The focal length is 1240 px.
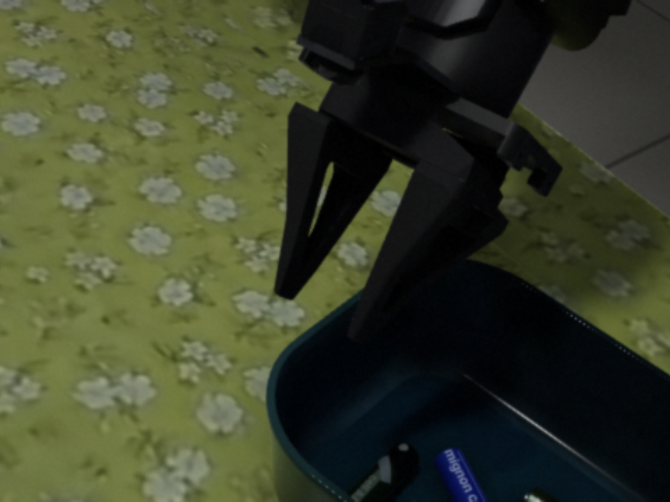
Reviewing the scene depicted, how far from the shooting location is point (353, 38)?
41.0 cm

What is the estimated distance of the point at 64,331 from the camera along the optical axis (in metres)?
0.582

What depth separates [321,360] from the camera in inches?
21.45

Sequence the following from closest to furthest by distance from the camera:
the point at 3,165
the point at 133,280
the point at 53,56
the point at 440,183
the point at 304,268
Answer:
1. the point at 440,183
2. the point at 304,268
3. the point at 133,280
4. the point at 3,165
5. the point at 53,56

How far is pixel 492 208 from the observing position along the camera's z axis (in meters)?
0.490

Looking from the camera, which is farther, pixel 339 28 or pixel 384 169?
pixel 384 169

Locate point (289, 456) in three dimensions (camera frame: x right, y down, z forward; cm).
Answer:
(-1.8, 8.0, 47.9)

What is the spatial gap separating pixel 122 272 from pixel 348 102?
191 mm

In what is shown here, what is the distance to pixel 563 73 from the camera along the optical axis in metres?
2.313

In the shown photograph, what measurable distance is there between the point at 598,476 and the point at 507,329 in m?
0.080

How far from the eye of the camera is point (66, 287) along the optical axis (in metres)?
0.604

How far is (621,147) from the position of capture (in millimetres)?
2168

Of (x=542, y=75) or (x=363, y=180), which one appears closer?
(x=363, y=180)

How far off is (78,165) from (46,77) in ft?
0.270

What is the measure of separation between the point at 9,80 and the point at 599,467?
0.397 metres

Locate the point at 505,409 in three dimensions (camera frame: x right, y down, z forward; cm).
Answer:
(8.3, 7.7, 60.1)

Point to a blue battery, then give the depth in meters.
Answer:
(459, 483), 0.546 meters

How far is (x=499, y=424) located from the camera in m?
0.594
